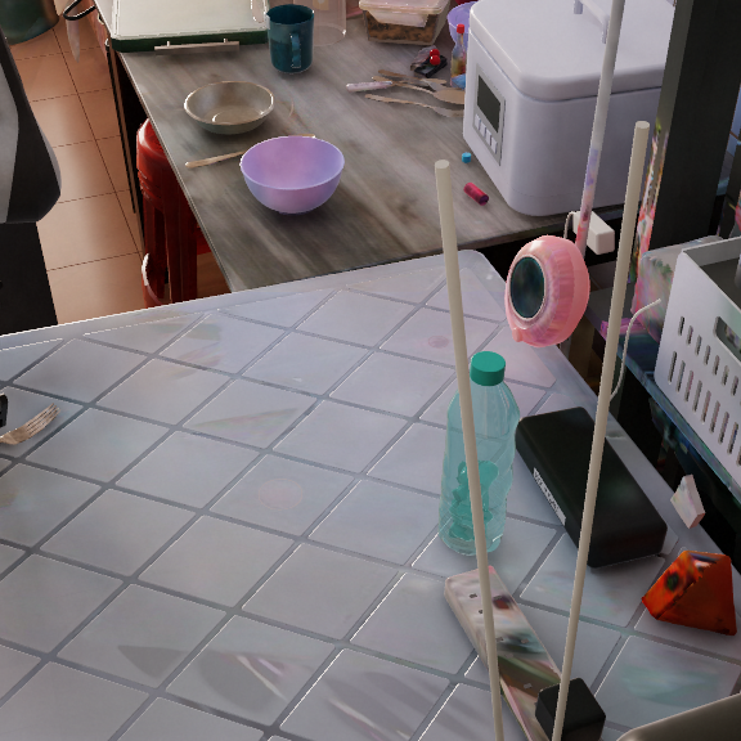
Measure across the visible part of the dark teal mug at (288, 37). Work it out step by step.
Real size ≈ 12.0 cm
Edges: (288, 4), (288, 73)
Apparent size = 73 - 4 = 69 px
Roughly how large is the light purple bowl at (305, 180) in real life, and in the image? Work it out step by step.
Real size ≈ 13.7 cm
Edges: (243, 175), (340, 175)
Apparent size = 340 - 243 = 97 px
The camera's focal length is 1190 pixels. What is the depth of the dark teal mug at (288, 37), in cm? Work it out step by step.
Depth = focal length * real size / apparent size = 1190 * 12.0 / 69 = 207.0 cm
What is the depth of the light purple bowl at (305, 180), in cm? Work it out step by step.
Depth = focal length * real size / apparent size = 1190 * 13.7 / 97 = 168.1 cm
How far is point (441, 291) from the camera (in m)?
1.575
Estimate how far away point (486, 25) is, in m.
1.682
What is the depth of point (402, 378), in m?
1.429
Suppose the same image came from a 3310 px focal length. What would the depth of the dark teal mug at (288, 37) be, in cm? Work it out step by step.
Depth = focal length * real size / apparent size = 3310 * 12.0 / 69 = 575.7 cm
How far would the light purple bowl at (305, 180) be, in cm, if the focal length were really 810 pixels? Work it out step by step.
Depth = focal length * real size / apparent size = 810 * 13.7 / 97 = 114.4 cm
